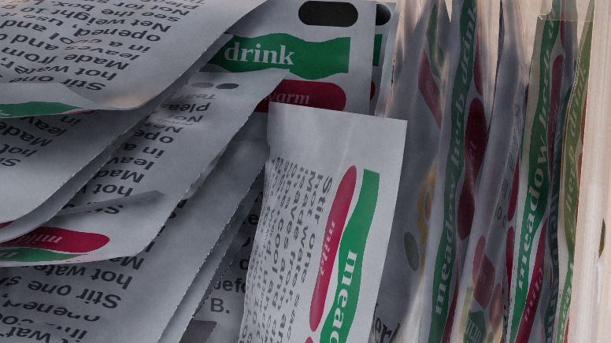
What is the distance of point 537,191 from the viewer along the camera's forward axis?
124 mm

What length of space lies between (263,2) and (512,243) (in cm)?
7.4

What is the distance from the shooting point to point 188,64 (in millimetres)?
152

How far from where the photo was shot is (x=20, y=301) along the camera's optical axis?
154 mm

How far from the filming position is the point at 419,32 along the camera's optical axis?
139 mm

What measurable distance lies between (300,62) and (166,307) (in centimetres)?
5.1

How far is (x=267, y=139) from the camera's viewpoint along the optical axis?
0.182 meters

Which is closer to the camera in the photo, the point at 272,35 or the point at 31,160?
the point at 31,160

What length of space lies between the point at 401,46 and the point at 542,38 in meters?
0.029

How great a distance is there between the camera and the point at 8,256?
0.133 m

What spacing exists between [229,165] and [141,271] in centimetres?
2.7

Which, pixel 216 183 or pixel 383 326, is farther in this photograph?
pixel 216 183

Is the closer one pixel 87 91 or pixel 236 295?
pixel 87 91

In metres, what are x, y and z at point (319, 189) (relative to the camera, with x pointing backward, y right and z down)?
(-0.139, 0.002, 0.002)

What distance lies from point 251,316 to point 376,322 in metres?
0.024

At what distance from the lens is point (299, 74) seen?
0.183 meters

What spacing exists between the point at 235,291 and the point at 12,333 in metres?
0.045

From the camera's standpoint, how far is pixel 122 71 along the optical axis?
0.150 m

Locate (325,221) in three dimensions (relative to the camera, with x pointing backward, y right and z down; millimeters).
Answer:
(-132, 2, 6)

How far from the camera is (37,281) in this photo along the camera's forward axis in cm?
15.7

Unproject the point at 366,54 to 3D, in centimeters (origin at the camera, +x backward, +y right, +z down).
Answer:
(-18.0, 1.0, -1.9)
